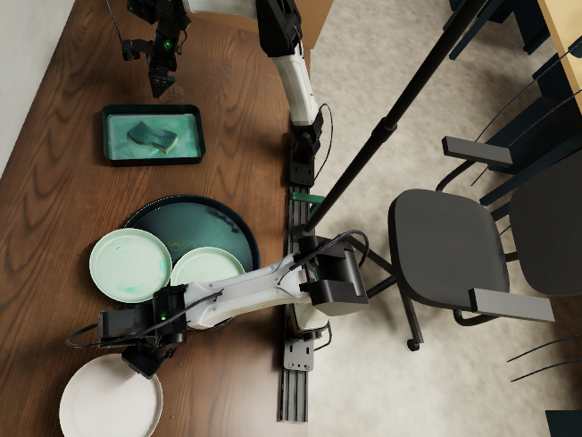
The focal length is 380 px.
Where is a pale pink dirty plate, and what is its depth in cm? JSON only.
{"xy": [125, 399], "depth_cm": 74.1}
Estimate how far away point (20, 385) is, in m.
0.776
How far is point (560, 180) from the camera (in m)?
1.302
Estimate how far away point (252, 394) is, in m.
0.855
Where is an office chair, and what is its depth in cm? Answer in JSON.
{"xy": [430, 232], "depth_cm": 146.1}
